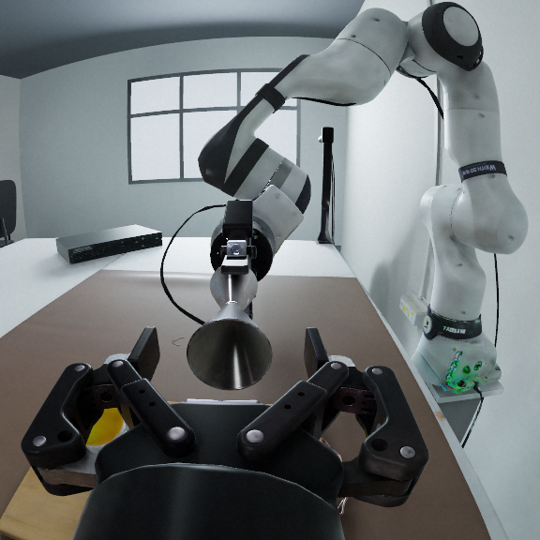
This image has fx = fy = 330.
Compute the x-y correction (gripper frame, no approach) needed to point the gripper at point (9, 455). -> Shift 28.6 cm to the left and 20.8 cm down.
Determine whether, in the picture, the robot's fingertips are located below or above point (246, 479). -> In the picture, the robot's fingertips are above point (246, 479).
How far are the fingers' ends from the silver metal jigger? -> About 2.2 cm from the silver metal jigger.
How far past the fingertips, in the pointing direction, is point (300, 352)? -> Something like 30.7 cm.
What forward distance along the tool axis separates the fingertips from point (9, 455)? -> Point (9, 455): 2.7 cm.
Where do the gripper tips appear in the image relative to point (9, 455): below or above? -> In the image, the gripper tips are above point (9, 455).
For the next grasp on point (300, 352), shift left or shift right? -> Right, that's it.
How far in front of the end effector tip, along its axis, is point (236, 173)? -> That'd be 30.2 cm.
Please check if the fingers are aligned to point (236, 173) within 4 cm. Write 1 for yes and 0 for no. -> 0
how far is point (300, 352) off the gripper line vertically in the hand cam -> Nudge it 20.9 cm down.
